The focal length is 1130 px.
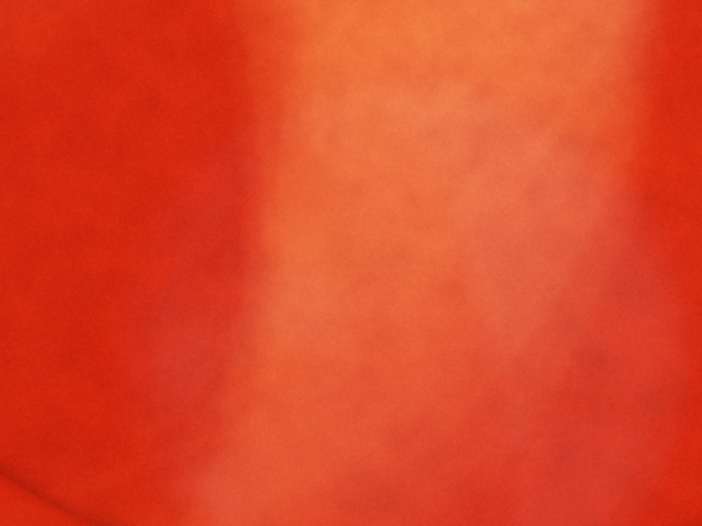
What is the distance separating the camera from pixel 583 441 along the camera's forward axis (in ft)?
0.399

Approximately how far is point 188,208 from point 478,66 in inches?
1.53

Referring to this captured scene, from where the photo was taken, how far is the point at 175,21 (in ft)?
0.464

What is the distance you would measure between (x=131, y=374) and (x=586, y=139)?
0.059 m

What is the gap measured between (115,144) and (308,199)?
0.024 meters

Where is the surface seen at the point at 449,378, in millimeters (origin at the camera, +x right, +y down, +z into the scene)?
(11, 13, 125)

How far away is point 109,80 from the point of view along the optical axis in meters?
0.139

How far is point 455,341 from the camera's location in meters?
0.126

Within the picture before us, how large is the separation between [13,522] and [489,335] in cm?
5.3

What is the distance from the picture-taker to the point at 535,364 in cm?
12.5

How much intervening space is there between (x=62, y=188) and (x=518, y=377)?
5.7 cm

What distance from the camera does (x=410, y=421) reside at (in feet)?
0.404

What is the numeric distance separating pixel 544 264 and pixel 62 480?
0.189ft

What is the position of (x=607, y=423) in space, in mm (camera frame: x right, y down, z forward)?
(28, 17, 122)

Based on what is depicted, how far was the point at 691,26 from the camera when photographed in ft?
0.451

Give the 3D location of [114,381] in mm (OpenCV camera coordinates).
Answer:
(-26, 13, 127)

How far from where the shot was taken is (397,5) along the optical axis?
0.140 meters

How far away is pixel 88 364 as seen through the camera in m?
0.127
